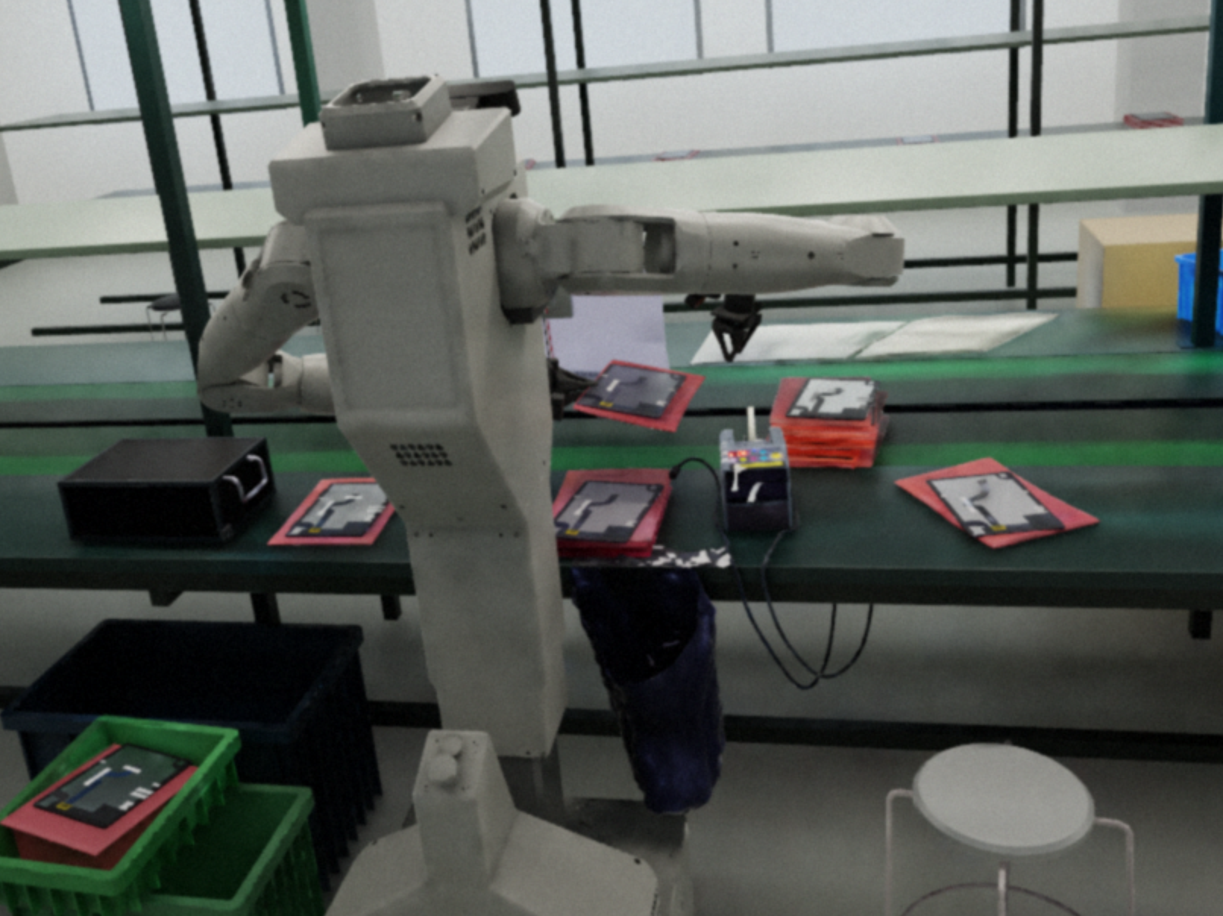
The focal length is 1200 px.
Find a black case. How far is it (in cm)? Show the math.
Position in the image: (213, 479)
Edge pixels: (59, 489), (275, 489)
Span in the image = 275 - 59 = 216 px
Actual span: about 39.7 cm
Distance = focal length * actual span / span in the image = 1200 * 39.7 / 216 = 220.6 cm
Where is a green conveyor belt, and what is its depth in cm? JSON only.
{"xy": [1103, 442], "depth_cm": 225.5}
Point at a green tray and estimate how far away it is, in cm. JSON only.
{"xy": [87, 897], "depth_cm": 187.2}
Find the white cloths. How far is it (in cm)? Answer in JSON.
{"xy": [988, 334], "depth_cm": 288.0}
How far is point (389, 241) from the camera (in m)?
1.423
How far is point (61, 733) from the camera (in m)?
2.326
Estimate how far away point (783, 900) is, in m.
2.201
